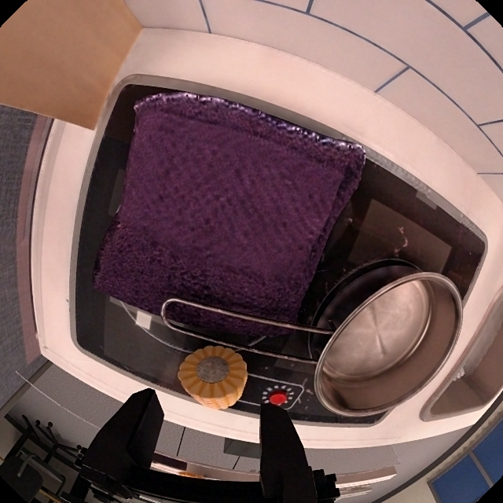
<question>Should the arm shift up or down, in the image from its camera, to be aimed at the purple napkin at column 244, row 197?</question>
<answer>Up.</answer>
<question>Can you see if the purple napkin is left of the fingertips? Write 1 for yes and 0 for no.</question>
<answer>0</answer>
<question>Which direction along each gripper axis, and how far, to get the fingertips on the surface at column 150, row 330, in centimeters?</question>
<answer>4.1 centimetres left, 1.8 centimetres up, 4.2 centimetres forward.</answer>
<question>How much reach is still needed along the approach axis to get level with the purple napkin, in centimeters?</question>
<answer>Approx. 2.6 centimetres.</answer>
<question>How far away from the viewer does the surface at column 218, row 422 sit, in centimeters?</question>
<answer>Approx. 15.4 centimetres.</answer>
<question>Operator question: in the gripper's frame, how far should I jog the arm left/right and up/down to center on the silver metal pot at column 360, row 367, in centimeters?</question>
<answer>9.4 centimetres right, 1.3 centimetres down.</answer>
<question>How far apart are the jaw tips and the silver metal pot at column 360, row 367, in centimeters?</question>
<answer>Approx. 10.3 centimetres.</answer>
